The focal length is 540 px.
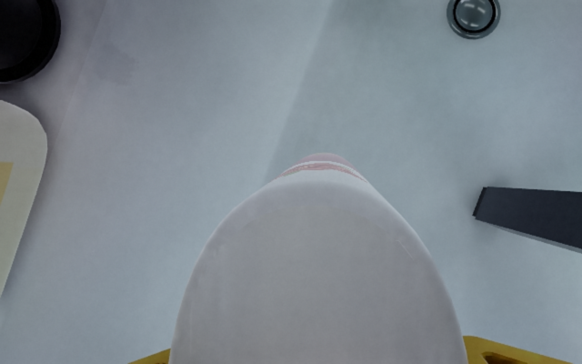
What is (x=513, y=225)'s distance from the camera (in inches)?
20.54

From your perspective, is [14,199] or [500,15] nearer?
[14,199]

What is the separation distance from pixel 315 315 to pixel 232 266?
0.011m

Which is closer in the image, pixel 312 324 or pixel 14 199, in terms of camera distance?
pixel 312 324

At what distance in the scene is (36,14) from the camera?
0.667 ft

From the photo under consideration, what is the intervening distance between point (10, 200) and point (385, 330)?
6.79 inches

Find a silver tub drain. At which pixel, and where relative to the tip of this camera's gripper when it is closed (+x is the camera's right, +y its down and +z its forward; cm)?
[474, 11], offset (21.7, -23.8, 56.3)

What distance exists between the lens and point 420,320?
0.061 meters

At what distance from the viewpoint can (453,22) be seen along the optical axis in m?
0.665

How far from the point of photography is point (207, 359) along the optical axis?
6.3 cm

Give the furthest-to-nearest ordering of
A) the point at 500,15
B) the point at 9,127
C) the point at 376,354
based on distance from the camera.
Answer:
the point at 500,15
the point at 9,127
the point at 376,354

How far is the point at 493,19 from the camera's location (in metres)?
0.663

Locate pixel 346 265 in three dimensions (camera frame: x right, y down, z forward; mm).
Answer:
(6, 9, 62)

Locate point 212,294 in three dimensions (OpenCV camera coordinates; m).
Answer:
(-0.009, 0.013, 0.063)

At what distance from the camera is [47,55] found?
211 millimetres

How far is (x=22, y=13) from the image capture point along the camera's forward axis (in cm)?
19.4
